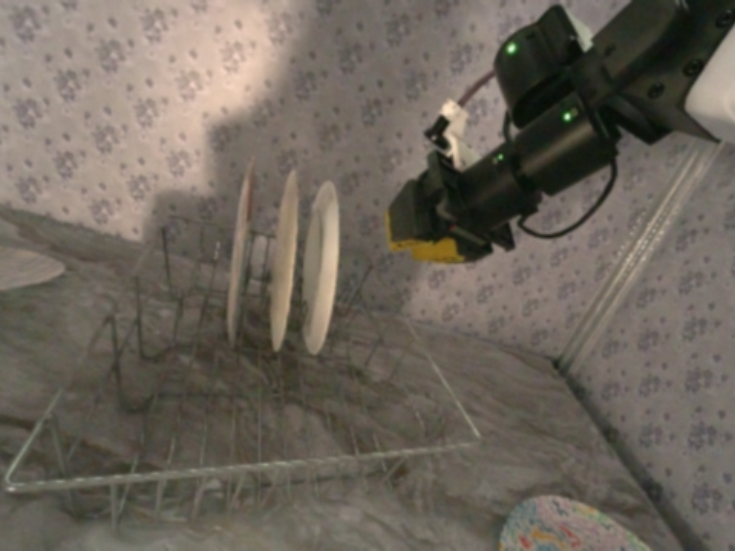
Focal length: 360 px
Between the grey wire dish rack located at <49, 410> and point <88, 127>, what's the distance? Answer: 22.5 inches.
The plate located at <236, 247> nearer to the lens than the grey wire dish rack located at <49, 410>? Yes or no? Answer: No.
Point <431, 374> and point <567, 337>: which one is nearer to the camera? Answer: Point <431, 374>.
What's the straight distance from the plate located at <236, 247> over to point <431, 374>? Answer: 15.1 inches.
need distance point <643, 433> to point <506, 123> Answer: 24.8 inches.
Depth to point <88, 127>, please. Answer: 25.6 inches.
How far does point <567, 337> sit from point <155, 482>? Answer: 31.9 inches.
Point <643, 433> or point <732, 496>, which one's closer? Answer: Point <732, 496>.
